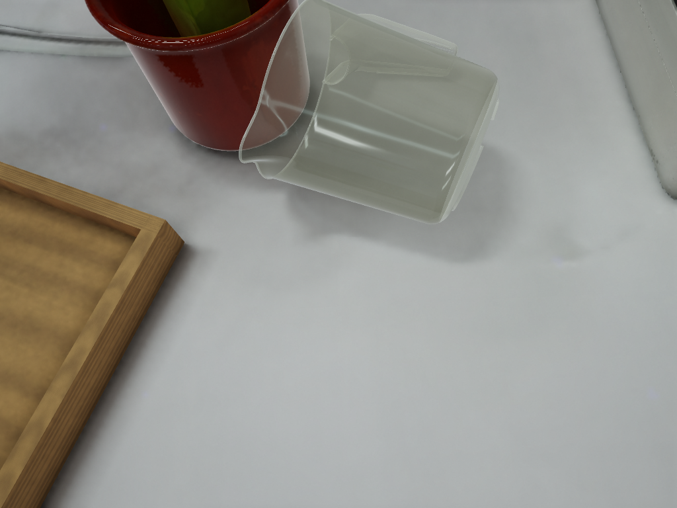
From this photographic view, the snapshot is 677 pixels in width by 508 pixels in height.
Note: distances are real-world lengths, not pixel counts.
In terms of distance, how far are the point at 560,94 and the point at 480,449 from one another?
0.616 feet

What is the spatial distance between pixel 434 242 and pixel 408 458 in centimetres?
9.7

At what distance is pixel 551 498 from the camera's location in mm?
190

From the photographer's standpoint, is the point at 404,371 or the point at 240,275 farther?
the point at 240,275

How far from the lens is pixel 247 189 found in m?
0.250

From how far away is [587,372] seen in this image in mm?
207

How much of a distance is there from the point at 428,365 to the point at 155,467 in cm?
12.2

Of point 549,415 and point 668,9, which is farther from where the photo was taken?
point 668,9

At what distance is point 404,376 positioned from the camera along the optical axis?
0.690 ft

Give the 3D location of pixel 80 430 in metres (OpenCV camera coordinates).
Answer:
(-0.110, 0.075, 0.208)

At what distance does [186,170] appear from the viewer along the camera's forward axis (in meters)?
0.256

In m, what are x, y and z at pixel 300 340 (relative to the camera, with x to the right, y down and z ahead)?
(-0.017, 0.039, 0.219)

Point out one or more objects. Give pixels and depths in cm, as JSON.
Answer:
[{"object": "clear cup", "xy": [338, 80], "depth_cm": 18.0}, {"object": "wooden tray", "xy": [136, 292], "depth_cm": 21.4}]

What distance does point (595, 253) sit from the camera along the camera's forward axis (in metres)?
0.227

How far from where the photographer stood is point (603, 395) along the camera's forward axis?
0.203m

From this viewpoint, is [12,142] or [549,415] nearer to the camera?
[549,415]

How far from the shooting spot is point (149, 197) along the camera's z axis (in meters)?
0.252

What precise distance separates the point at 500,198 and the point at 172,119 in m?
0.169
